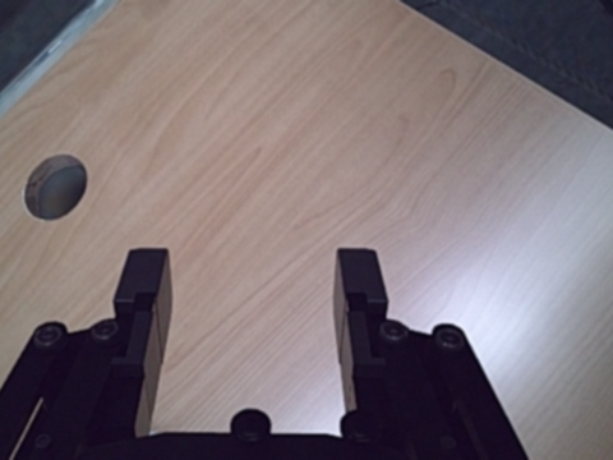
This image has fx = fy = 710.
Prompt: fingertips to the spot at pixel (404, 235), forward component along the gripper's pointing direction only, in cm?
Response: 21.0 cm in the pointing direction.

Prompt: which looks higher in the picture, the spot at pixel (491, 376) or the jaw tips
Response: In the picture, the jaw tips appear higher than the spot at pixel (491, 376).

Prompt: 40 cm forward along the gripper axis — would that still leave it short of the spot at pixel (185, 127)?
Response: No.

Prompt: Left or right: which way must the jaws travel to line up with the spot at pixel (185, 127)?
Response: For the spot at pixel (185, 127), it's left.

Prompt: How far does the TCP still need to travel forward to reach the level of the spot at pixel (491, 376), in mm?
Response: Around 136 mm forward.

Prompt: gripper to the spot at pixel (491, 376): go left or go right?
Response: Right.

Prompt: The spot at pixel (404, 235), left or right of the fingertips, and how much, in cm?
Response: 8.1 cm to the right or so.

